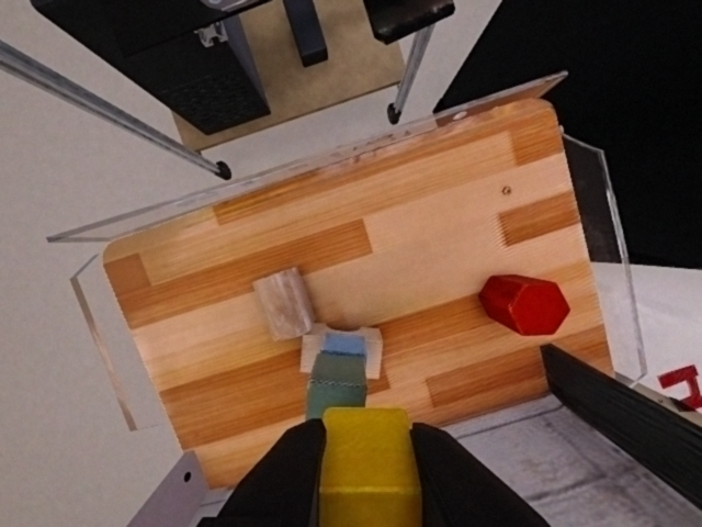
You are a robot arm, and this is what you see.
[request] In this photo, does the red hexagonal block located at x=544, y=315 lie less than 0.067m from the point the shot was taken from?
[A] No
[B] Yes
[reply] [A] No
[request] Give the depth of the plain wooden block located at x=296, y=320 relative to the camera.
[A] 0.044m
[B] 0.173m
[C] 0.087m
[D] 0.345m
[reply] [B] 0.173m
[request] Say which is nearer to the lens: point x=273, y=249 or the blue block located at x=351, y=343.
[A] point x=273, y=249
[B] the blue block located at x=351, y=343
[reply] [B] the blue block located at x=351, y=343
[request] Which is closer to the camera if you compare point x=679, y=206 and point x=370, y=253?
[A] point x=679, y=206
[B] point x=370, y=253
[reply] [B] point x=370, y=253
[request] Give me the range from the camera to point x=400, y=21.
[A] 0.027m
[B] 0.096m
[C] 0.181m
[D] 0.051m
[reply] [C] 0.181m
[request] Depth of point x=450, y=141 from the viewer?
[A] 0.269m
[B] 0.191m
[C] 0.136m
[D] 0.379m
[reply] [B] 0.191m
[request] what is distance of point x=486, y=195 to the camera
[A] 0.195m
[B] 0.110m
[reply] [A] 0.195m
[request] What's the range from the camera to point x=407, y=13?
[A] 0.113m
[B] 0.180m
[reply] [B] 0.180m
